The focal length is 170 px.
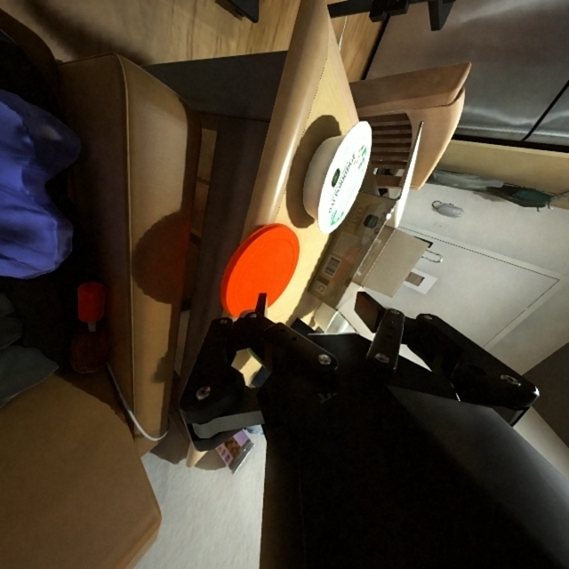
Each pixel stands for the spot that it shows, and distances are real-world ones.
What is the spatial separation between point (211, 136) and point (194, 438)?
1.073 meters

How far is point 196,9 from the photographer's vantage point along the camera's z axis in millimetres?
566

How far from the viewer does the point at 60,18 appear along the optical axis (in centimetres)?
41.4

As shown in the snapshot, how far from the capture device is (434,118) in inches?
12.51

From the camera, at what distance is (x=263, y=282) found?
0.845 feet

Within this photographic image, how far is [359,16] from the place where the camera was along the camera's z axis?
1.071m

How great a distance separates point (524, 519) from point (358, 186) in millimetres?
337

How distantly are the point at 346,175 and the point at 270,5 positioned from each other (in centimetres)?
114.0

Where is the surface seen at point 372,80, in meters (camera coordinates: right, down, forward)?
(0.150, -0.346, 0.284)

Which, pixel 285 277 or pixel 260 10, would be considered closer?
pixel 285 277

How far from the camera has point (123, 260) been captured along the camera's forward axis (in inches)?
8.62

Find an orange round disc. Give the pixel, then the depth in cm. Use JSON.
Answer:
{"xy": [272, 276], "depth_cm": 26.9}

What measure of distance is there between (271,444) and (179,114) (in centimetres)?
28.4

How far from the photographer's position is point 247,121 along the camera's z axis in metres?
0.216

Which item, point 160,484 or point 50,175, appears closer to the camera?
point 50,175

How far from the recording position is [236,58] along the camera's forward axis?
207mm

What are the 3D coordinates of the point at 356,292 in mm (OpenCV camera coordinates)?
(281, 30, 660)

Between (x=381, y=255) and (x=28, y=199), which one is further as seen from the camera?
(x=381, y=255)

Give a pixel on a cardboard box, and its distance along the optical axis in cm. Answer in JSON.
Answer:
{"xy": [360, 228], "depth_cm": 38.6}
